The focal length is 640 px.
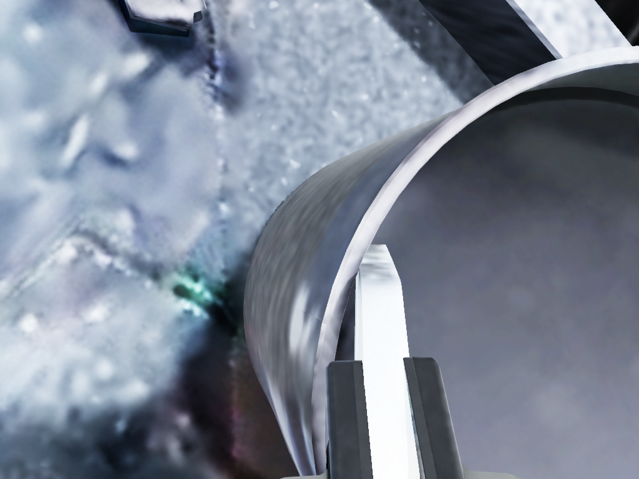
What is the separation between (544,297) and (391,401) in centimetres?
11.1

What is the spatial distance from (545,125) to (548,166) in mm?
14

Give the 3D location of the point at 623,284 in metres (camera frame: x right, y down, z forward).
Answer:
(0.103, 0.015, 0.215)

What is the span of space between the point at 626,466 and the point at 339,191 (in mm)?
134

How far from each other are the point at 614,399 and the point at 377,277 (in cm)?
11.8

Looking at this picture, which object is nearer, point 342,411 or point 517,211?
point 342,411

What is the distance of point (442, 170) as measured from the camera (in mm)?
199

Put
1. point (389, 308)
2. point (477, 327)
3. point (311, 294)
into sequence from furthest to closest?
point (477, 327) → point (311, 294) → point (389, 308)

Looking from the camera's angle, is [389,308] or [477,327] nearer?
[389,308]

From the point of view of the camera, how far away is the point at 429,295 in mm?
198

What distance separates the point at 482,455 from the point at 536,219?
7.8cm

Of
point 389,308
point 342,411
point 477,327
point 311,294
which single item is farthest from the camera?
point 477,327

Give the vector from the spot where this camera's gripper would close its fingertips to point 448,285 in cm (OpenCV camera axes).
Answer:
(2.8, -1.8, 6.8)

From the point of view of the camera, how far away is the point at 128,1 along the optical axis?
0.304 m

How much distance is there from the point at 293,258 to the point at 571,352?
0.325 feet

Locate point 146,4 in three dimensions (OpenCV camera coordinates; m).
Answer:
(-0.083, -0.113, 0.306)

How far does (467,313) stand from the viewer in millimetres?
201

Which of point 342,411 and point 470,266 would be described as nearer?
point 342,411

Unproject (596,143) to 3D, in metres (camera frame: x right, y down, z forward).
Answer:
(0.093, -0.032, 0.213)

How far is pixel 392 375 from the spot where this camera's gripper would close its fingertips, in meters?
0.013

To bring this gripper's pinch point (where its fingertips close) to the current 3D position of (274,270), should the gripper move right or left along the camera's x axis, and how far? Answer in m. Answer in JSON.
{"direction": "left", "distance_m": 0.030}

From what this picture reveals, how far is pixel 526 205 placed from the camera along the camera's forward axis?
0.677 ft

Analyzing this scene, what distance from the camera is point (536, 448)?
0.207 meters

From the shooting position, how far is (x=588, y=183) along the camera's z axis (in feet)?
0.696

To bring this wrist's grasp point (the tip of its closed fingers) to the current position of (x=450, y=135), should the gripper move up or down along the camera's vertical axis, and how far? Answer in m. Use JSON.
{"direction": "up", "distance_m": 0.059}

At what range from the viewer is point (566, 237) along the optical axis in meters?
0.210

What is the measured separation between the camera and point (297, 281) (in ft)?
0.680
